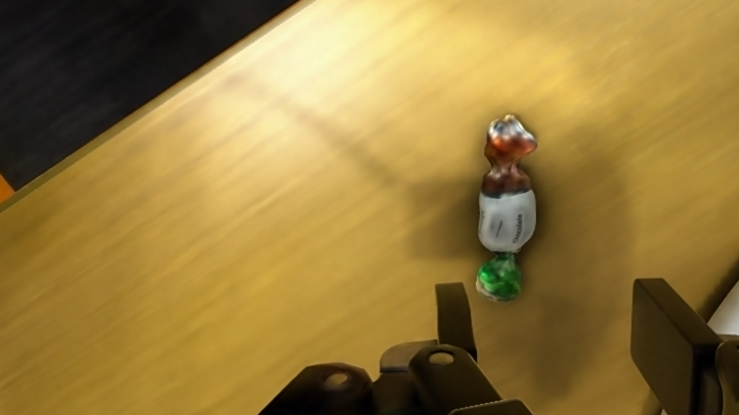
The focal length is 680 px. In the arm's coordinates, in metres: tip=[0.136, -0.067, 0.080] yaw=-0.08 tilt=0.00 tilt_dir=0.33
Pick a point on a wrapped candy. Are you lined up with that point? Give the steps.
Wrapped candy: pixel (501, 228)
Spot straight below the gripper: (510, 238)
Gap right in the image ≈ -0.003 m
Gap up in the image ≈ 0.004 m
Image right, in the arm's axes = (cos(yaw), sin(yaw)) = (cos(-0.08), sin(-0.08)) = (0.997, -0.080)
Image up, in the arm's axes = (-sin(yaw), cos(yaw)) = (0.080, 0.997)
Move = gap right × image right + gap up × image up = -0.003 × (0.997, -0.080) + 0.004 × (0.080, 0.997) = (-0.003, 0.004) m
New position = tip + move = (0.136, -0.067) + (-0.003, 0.004) = (0.133, -0.063) m
Distance to move = √((-0.003)² + 0.004²) = 0.005 m
Lined up (within 0.02 m)? 0.005 < 0.02, so yes
